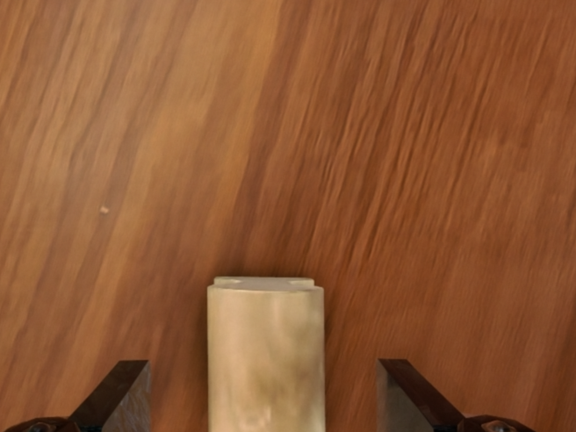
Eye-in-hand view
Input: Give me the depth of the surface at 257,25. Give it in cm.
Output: 15 cm
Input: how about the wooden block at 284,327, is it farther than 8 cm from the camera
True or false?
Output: true
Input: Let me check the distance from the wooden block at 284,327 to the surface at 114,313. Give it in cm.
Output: 6 cm
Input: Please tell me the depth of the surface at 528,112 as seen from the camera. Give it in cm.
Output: 16 cm
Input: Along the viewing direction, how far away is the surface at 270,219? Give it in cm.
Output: 15 cm
